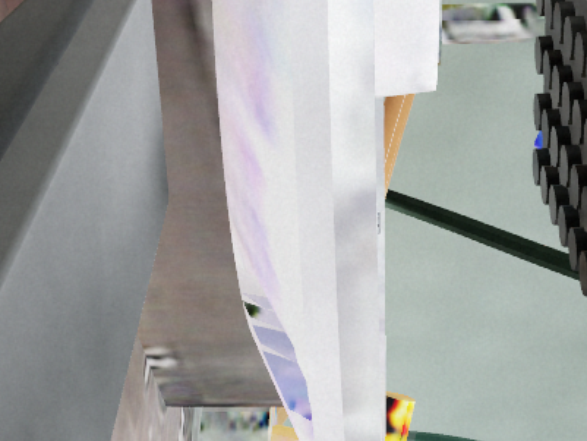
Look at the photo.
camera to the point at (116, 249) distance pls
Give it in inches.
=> About 3.3 inches from the camera.
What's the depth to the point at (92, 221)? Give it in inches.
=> It's about 3.0 inches away.
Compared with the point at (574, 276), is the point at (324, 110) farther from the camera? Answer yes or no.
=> no
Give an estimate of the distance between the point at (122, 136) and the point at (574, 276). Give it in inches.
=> That's roughly 23.7 inches.
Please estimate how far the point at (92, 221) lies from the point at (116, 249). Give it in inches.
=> ~0.3 inches
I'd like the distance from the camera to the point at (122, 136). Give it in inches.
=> Around 3.5 inches.
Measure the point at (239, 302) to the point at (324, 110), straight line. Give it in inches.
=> I get 4.4 inches.
